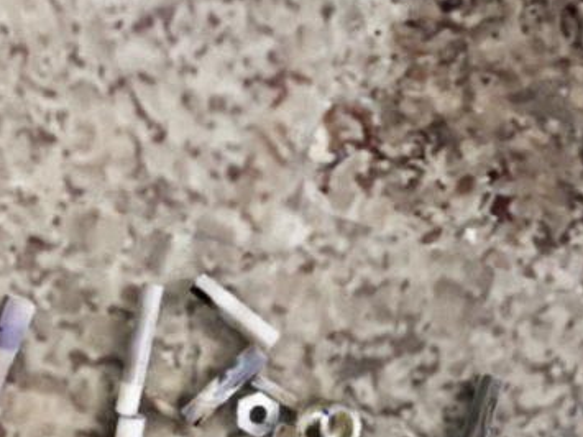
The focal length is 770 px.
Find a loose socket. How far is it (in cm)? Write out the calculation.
Pixel: (330, 427)
Endpoints: (297, 414), (359, 434)
Apparent size = sqrt((359 - 297)^2 + (434 - 414)^2) = 65 px
Physical size: about 1.9 cm
Distance = focal length * physical size / apparent size = 770 * 1.9 / 65 = 22.5 cm
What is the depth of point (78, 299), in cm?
23.5
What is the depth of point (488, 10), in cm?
24.2
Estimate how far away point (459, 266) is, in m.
0.24
